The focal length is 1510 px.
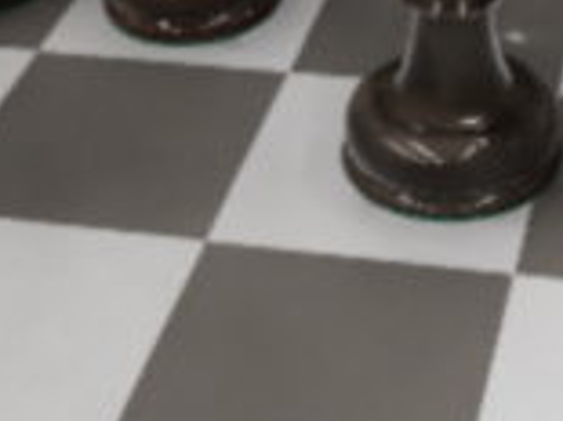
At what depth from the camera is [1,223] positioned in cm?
19.9

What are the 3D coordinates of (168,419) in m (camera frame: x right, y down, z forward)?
(-0.012, 0.023, 0.168)

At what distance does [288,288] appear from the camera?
18.4 cm

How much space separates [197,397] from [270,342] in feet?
0.038

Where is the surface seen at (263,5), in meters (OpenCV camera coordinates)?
(-0.003, -0.031, 0.232)

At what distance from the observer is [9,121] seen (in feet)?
0.715

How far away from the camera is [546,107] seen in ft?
0.629

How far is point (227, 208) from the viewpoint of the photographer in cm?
19.7

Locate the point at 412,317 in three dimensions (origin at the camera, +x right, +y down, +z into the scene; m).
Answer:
(0.015, 0.013, 0.177)

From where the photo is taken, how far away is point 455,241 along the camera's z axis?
18.8cm

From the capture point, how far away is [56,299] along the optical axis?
18.6 cm

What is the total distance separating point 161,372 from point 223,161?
0.041m

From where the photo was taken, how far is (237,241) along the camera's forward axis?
0.192 m

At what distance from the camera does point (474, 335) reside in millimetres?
174

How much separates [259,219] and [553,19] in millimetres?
62
